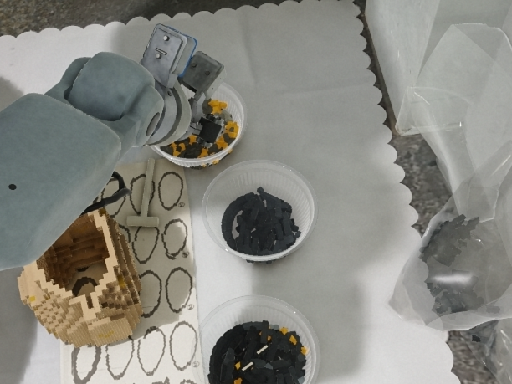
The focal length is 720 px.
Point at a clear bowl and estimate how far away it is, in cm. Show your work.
Position in the image: (205, 332)
Edge pixels: (190, 358), (321, 358)
Size in the image = 321 - 190 = 131 px
Physical size ≈ 14.7 cm
Distance = focal length · physical size / size in the image = 720 · 14.7 / 131 = 80.8 cm
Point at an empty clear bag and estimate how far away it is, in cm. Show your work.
Position in the image: (446, 103)
Edge pixels: (431, 53), (496, 150)
Size in the image = √((496 - 431)² + (150 - 53)²) = 117 px
Physical size ≈ 13.8 cm
Distance = focal length · physical size / size in the image = 720 · 13.8 / 117 = 84.9 cm
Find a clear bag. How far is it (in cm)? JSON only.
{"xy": [458, 248], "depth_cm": 83.0}
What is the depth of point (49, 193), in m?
0.554
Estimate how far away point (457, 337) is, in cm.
87.4
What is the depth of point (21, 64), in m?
1.140
